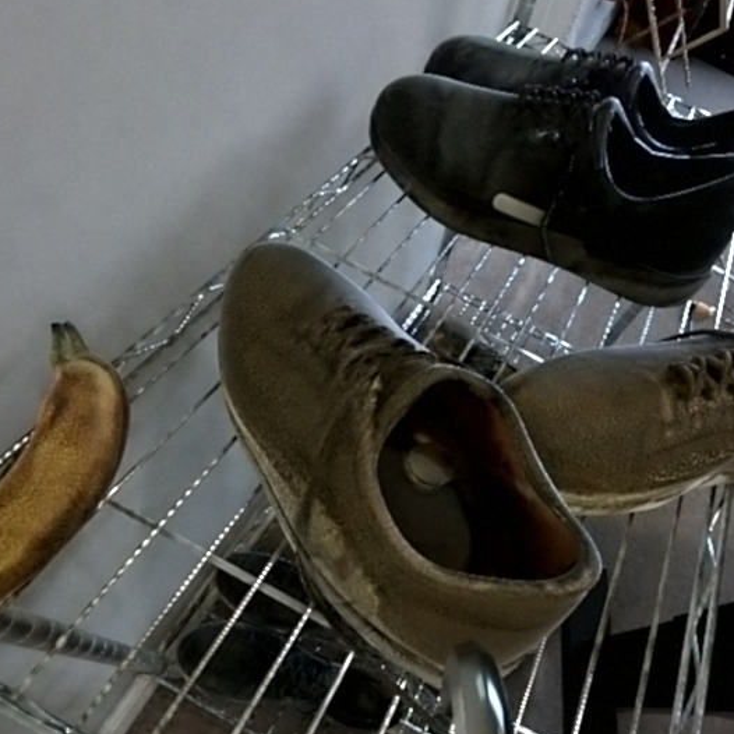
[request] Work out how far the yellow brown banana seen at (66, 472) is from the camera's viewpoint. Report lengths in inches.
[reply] around 8 inches
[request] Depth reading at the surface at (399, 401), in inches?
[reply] around 7 inches
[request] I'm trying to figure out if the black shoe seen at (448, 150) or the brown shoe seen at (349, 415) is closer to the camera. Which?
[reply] the brown shoe
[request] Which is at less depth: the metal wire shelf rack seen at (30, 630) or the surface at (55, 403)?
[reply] the surface at (55, 403)
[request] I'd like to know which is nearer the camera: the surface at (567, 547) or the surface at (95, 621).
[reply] the surface at (567, 547)
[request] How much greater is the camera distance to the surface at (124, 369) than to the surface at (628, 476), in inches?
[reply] around 6 inches
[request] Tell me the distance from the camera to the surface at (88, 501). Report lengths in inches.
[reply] around 8 inches
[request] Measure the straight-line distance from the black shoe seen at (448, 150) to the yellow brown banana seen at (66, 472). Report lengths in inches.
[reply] around 13 inches
